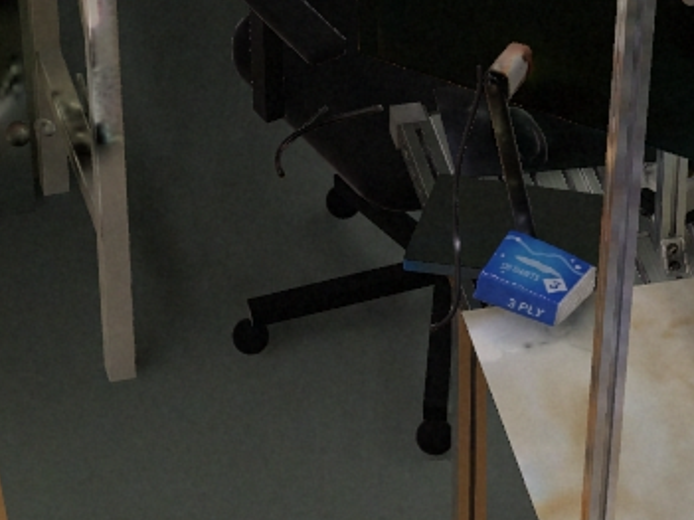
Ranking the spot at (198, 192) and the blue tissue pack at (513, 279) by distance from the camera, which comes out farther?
the spot at (198, 192)

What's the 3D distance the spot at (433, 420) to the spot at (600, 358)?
1.51 meters

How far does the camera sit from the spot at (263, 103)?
5.31 meters

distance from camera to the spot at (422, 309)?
5.70 meters

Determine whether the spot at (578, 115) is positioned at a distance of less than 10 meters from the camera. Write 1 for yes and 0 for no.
1

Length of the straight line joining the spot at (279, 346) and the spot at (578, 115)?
1.25 meters

